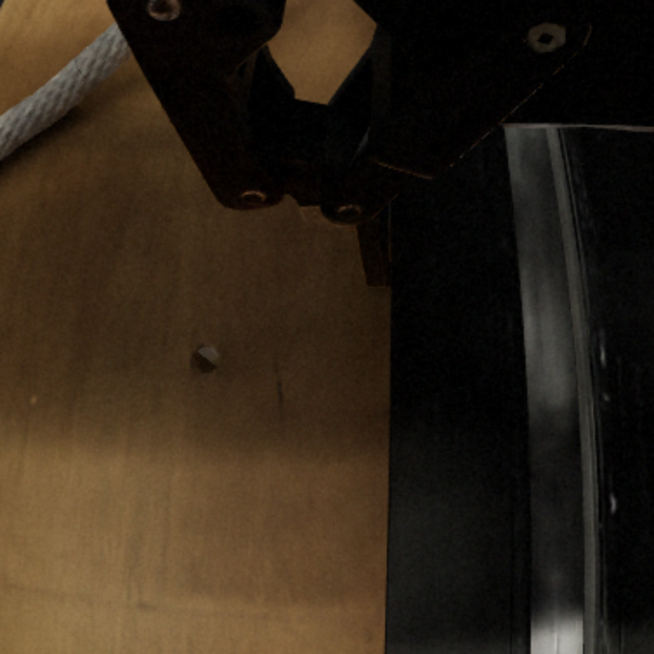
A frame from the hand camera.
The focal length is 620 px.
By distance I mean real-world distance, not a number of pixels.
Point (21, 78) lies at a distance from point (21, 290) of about 12 cm.
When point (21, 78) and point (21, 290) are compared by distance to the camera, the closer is point (21, 290).
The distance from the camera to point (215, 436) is 19 cm.
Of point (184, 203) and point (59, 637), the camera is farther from point (184, 203).
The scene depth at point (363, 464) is 18 cm.
